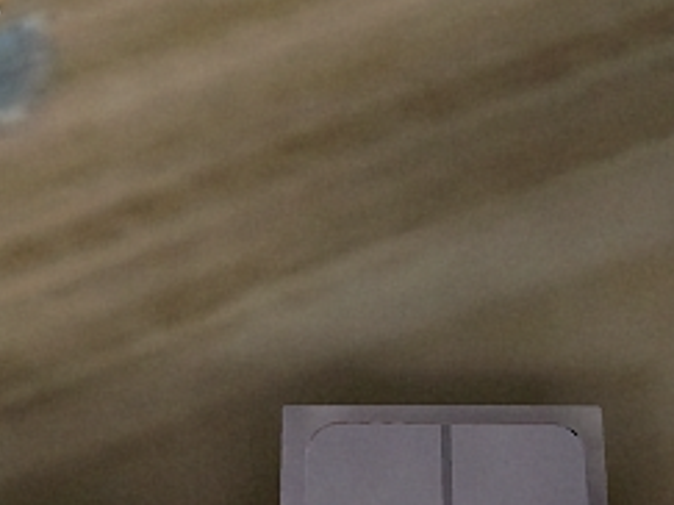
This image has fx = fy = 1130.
Query: Please tell me whether the point at (578, 448) or the point at (253, 331) is farther from the camera.
A) the point at (253, 331)
B) the point at (578, 448)
Result: A
Query: Determine whether the point at (162, 306) or the point at (594, 495) is closer to the camera.
A) the point at (594, 495)
B) the point at (162, 306)
Result: A
Query: distance camera the point at (203, 198)
A) 78 millimeters
B) 43 millimeters
C) 139 millimeters
Result: C
Query: Estimate how far from the lens the point at (658, 240) is.
A) 137 millimeters
B) 207 millimeters
Result: A
Query: Depth to the point at (81, 417), please.
A) 188 millimeters
B) 130 millimeters
Result: B
